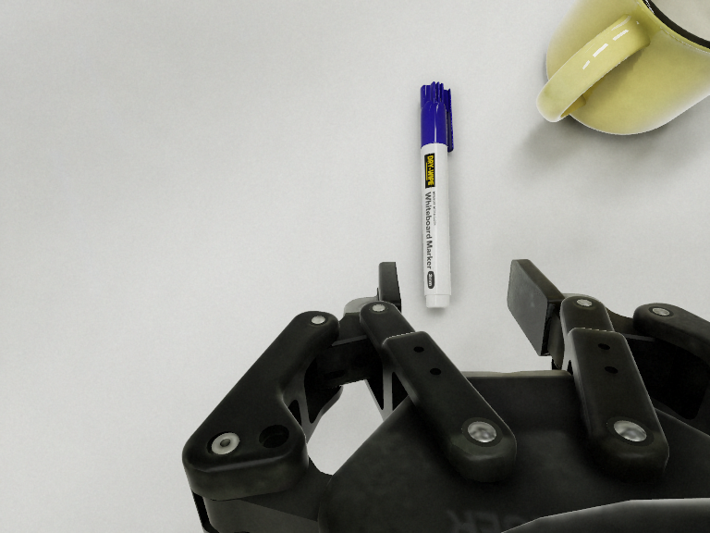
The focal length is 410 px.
Compute the depth of the white marker seen at <431, 204> in camera coordinates. In centimetres, please.
Answer:
23.1 centimetres
Report the depth value at the spot at pixel <476, 366>. In centimetres, please.
Answer:
23.5 centimetres
how far is the white marker seen at <431, 204> from the spot at pixel <84, 464> in real life
In centimetres, please.
Answer:
24.6 centimetres
Is the spot at pixel <296, 442> less than 3.3 centimetres away from where the picture was taken? Reply YES or NO.
Answer:
NO
From the spot at pixel <194, 25>, how far is the spot at pixel <476, 366> (centimetres)?
Answer:
27.5 centimetres
Length of the straight line joining the spot at pixel <295, 404> and the spot at pixel <593, 36> (centimetres)?
Answer:
22.2 centimetres
Range to the spot at pixel <295, 404> (centimetres)?
Answer:
10.4 centimetres
Would you say the spot at pixel <593, 36> is behind the spot at pixel <194, 25>, depth-wise, from the camera's view? Reply YES or NO.
Answer:
NO
